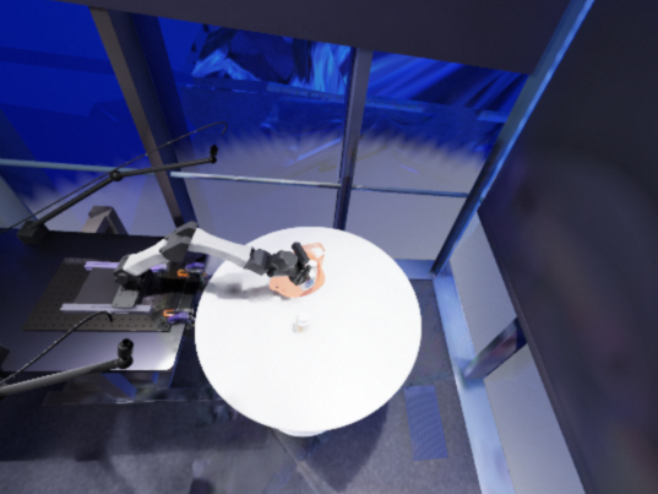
what is distance of the spot at x=215, y=335 to the camera
In centimeters, please. Approximately 136cm.
Estimate how far from the lens the spot at x=363, y=338 is. In centimeters, please. It's 139cm away.
If I'm looking through this camera, how far away is the spot at x=355, y=285? In centimeters, please. Roughly 154cm from the viewpoint.
The spot at x=556, y=55 is less than 300cm from camera, true? Yes.
Work out how far the spot at x=175, y=204 is from the spot at x=355, y=285. In centimeters, please. Best guess: 131cm.
Of the spot at x=522, y=101 and the spot at x=175, y=204, which sits deeper in the scene? Probably the spot at x=175, y=204.
Determine the distance from the spot at x=522, y=101 to the spot at x=107, y=23. In centimeters, please. Roughly 185cm.
Along the viewing direction, how far away is the spot at x=107, y=23? In centimeters, please. The depth is 147cm.
